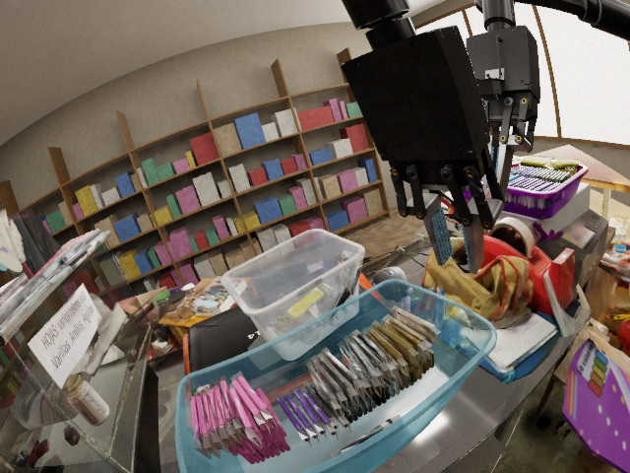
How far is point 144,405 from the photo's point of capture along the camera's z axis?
364 millimetres

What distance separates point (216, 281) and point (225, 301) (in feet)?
0.724

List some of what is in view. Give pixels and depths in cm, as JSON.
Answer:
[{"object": "translucent plastic box", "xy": [281, 280], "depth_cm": 50.4}, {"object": "white notepad", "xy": [508, 343], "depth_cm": 33.7}, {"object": "wrapped pink modelling clay bar", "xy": [209, 411], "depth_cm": 27.8}]

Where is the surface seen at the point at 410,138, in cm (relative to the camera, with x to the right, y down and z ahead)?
(7.5, -7.7, 21.3)

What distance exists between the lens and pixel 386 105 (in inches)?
8.23

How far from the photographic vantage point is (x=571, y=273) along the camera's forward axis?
34.0cm

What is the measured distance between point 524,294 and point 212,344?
1.810 ft

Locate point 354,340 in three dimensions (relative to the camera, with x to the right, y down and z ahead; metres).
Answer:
(0.054, 0.141, 0.380)

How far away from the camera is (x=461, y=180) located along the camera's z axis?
0.685 feet

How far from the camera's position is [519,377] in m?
0.285

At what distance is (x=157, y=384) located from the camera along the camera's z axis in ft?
1.521

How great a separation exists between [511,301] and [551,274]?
0.080m

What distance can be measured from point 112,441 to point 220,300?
131.7cm

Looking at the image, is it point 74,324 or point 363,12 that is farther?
point 74,324

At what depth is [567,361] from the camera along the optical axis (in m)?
0.549

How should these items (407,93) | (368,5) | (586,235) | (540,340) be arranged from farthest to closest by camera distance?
1. (586,235)
2. (540,340)
3. (407,93)
4. (368,5)

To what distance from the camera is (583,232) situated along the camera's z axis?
0.478 m

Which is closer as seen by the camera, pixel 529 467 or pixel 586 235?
pixel 586 235
